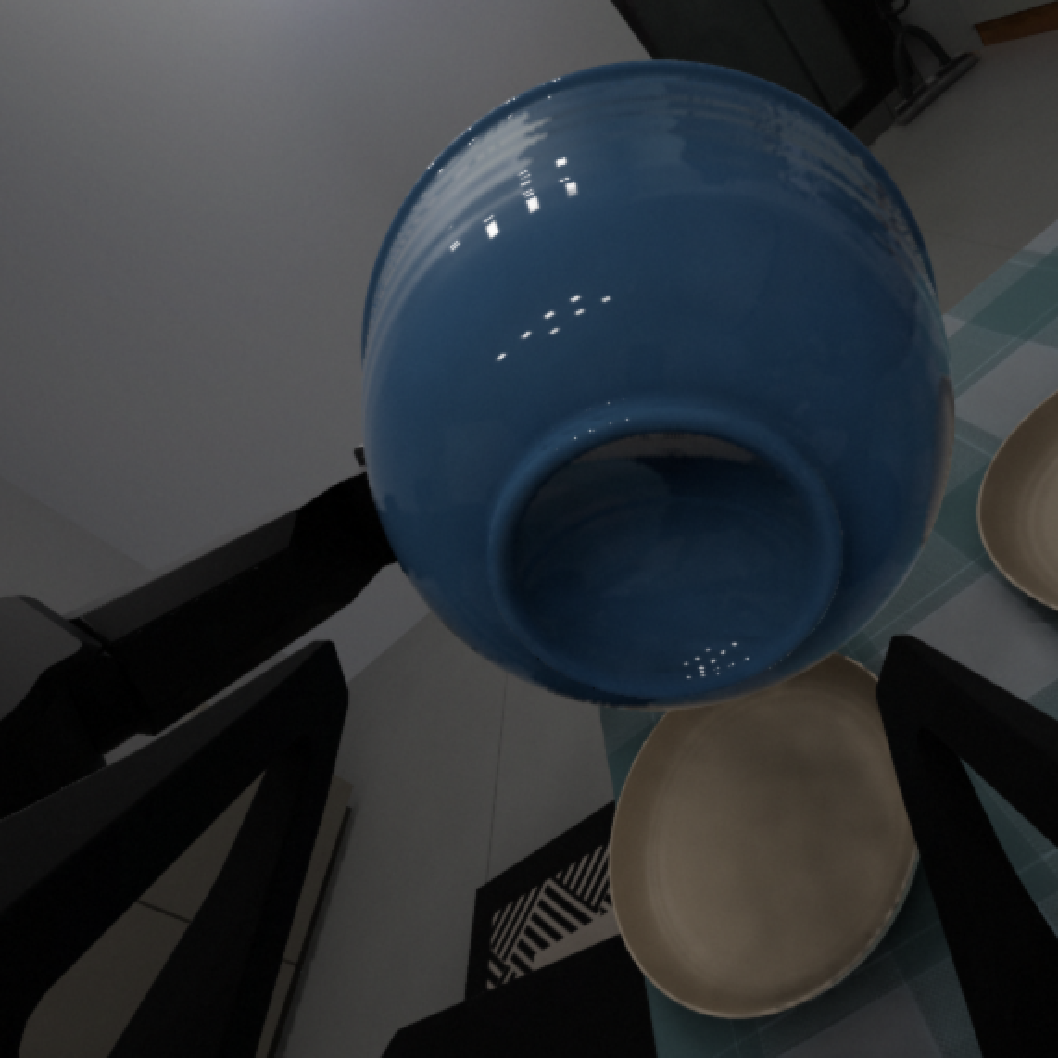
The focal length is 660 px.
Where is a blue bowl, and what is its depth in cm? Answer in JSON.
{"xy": [736, 267], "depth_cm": 11.1}
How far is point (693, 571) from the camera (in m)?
0.129
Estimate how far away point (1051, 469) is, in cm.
39.2
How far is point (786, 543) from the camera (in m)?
0.125
